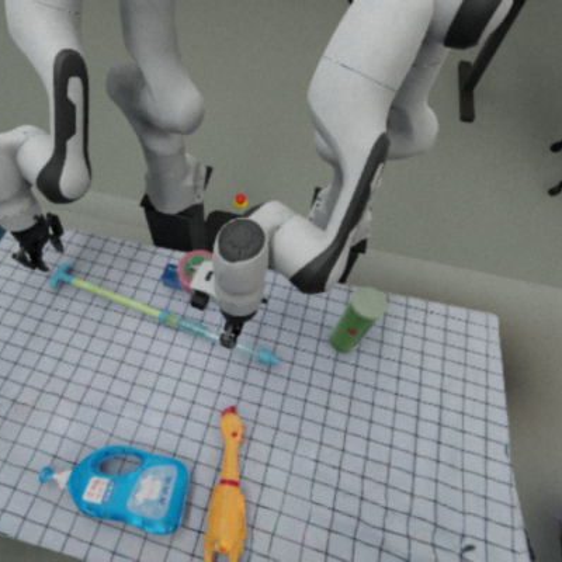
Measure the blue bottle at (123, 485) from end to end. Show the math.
Real size ≈ 23.0 cm
Endpoints: (71, 471), (185, 502)
Size in the image = √((185 − 71)² + (502 − 471)²) = 118 px
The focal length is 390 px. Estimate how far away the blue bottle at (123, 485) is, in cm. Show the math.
Distance = focal length × real size ÷ size in the image = 390 × 23.0 ÷ 118 = 76.0 cm
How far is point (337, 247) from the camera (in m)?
0.571
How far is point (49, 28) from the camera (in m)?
0.594
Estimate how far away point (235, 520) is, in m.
0.722
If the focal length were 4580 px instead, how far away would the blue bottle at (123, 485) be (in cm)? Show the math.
Distance = focal length × real size ÷ size in the image = 4580 × 23.0 ÷ 118 = 892.7 cm
